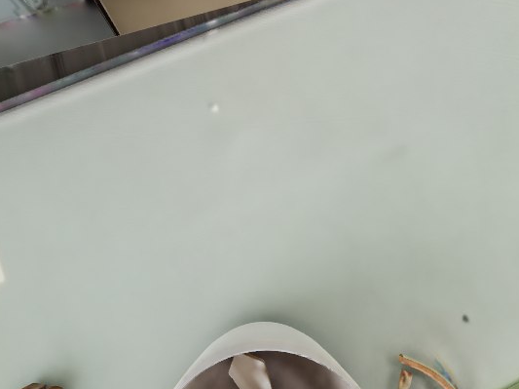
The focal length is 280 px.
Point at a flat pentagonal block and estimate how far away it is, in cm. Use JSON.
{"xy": [245, 372], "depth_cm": 13.3}
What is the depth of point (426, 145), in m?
0.165
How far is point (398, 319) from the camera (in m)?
0.152
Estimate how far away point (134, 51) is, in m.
0.183
